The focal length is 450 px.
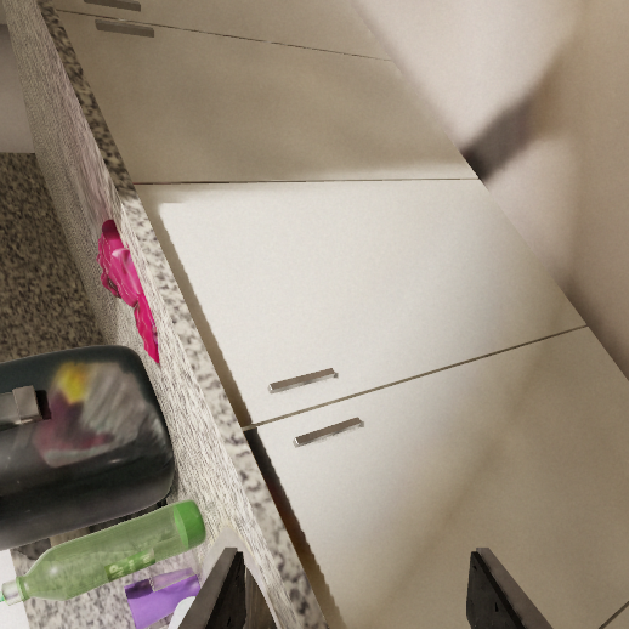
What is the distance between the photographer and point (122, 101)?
861 mm

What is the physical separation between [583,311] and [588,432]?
387 millimetres

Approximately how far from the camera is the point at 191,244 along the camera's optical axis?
710mm

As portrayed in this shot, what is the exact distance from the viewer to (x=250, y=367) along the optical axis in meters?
0.60

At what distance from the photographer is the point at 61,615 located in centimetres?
80.8

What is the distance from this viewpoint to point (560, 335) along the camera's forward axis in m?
0.87

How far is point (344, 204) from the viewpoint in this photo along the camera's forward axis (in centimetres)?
89.5

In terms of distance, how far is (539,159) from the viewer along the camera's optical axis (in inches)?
43.68

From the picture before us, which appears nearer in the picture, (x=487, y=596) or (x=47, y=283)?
(x=487, y=596)

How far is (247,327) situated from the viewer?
64.6 centimetres

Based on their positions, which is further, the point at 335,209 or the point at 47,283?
the point at 47,283

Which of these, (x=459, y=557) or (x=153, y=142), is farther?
(x=153, y=142)

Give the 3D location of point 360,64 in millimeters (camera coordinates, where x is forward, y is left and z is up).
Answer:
(1258, -116, 561)

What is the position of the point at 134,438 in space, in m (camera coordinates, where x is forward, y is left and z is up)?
(0.703, 0.283, -0.207)

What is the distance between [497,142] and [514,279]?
0.43 m

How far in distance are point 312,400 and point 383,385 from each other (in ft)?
0.39

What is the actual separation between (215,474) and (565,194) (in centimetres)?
95.9
